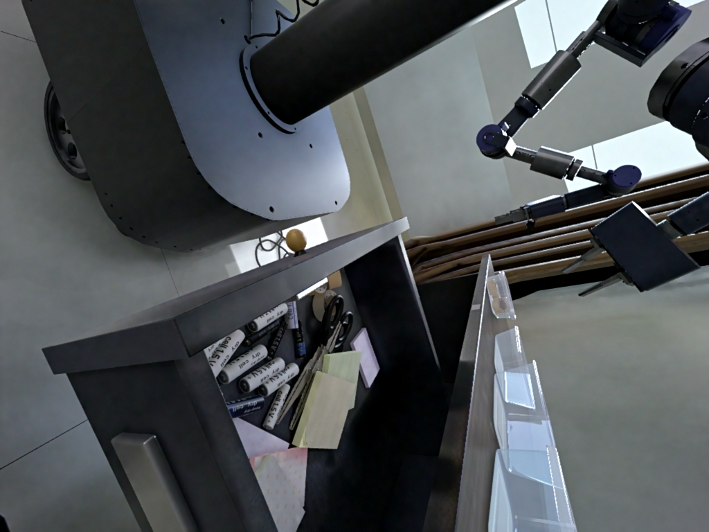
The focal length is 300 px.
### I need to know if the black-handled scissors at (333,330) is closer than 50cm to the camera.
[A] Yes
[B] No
A

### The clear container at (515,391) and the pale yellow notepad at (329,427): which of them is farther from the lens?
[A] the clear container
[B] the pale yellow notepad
A

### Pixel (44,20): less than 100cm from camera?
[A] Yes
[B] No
A

